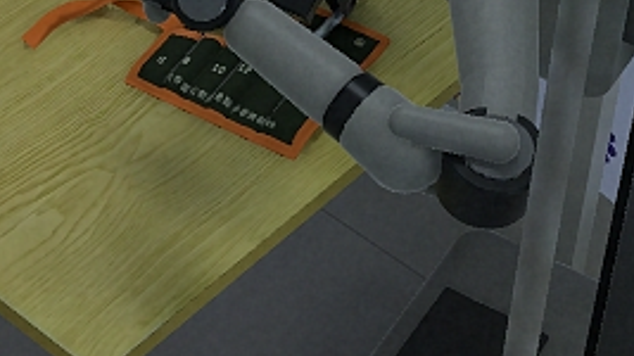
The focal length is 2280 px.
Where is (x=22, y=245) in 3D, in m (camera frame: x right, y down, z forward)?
(-0.287, 0.066, 2.226)

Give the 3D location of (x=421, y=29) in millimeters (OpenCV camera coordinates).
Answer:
(112, -159, 2447)

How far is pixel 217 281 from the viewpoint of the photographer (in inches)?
87.02

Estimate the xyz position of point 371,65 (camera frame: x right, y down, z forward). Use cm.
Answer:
(5.8, -11.9, 240.9)

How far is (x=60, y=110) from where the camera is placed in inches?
92.46

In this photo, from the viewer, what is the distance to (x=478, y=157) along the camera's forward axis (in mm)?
1897

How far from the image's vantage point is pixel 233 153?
7.605ft

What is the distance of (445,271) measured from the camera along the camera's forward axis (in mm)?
2947

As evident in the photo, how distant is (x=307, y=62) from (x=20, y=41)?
1.862 ft

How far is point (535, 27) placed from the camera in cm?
199.2

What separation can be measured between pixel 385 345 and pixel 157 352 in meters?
0.364

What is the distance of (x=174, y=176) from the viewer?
2294 millimetres

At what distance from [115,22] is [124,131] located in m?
0.160

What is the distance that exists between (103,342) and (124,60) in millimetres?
373

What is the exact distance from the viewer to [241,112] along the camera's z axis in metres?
2.337

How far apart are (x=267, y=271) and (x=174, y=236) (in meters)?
0.936

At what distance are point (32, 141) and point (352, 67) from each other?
1.631 feet

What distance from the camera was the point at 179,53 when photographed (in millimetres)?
2390
